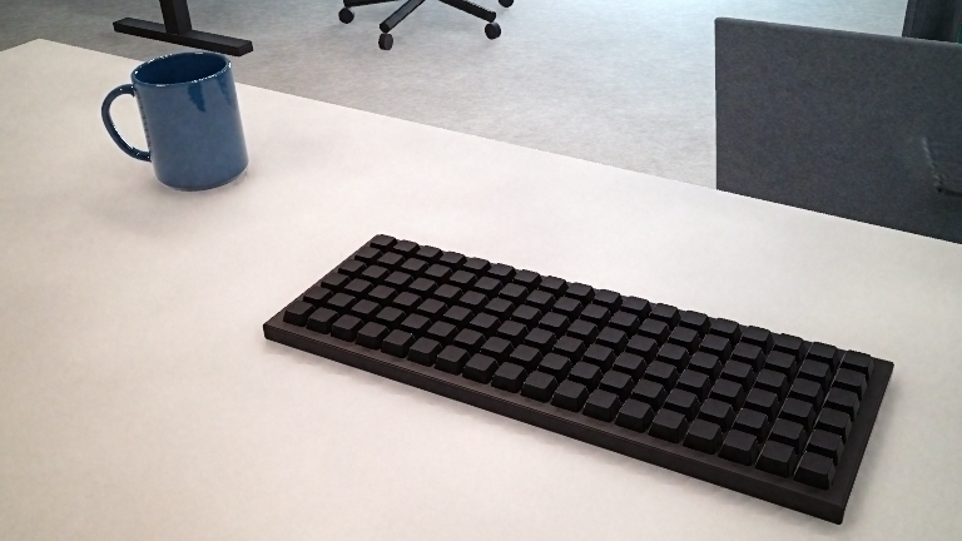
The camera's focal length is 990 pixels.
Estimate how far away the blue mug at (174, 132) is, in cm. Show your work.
Physical span ≈ 11.7 cm
Edges: (160, 57), (185, 191)
Span in the image = √((185 − 160)² + (191 − 57)²) = 136 px
Distance from the camera = focal length × physical span / span in the image = 990 × 11.7 / 136 = 85.2 cm
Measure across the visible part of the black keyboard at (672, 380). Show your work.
Physical span ≈ 35.1 cm
Edges: (332, 270), (869, 444)
Span in the image = √((869 − 332)² + (444 − 270)²) = 564 px
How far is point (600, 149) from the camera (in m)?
2.554
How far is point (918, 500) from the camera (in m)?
0.487
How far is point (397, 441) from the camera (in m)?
0.543
